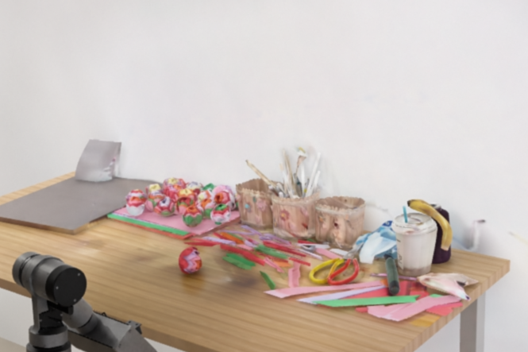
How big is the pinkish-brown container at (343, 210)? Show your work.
Actual size ≈ 10.8 cm
Edge pixels: (315, 221), (363, 221)
Size in the image = 363 − 315 = 48 px
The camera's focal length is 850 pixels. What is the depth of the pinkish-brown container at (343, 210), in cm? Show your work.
Distance from the camera = focal length × actual size / size in the image = 850 × 10.8 / 48 = 191.2 cm
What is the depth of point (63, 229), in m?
2.052
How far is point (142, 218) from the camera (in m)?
2.092
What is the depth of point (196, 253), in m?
1.814
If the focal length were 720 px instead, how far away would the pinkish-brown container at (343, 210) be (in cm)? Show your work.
Distance from the camera = focal length × actual size / size in the image = 720 × 10.8 / 48 = 162.0 cm
